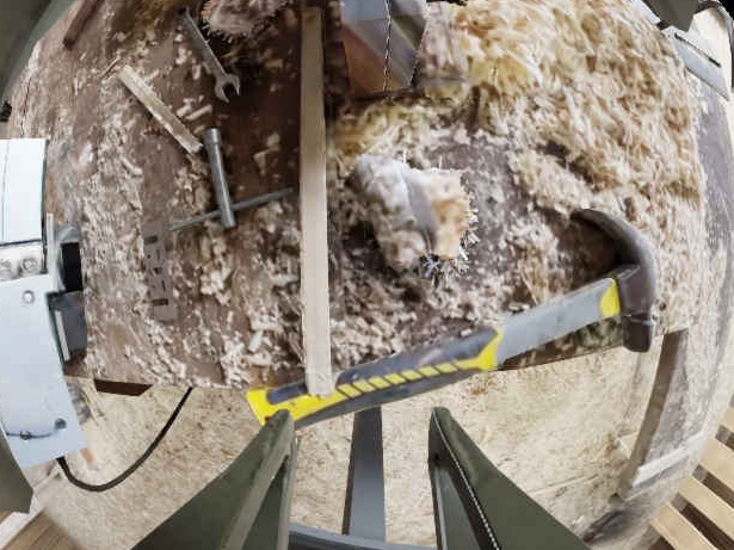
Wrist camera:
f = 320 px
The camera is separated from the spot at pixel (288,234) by 219 mm.
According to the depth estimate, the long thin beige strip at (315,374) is 207 mm from the camera.
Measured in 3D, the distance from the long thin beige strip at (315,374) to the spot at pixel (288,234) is 99 mm.
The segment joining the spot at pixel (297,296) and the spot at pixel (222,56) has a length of 207 mm.
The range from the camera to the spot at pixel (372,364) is 215 mm.
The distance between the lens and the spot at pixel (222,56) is 199 mm.
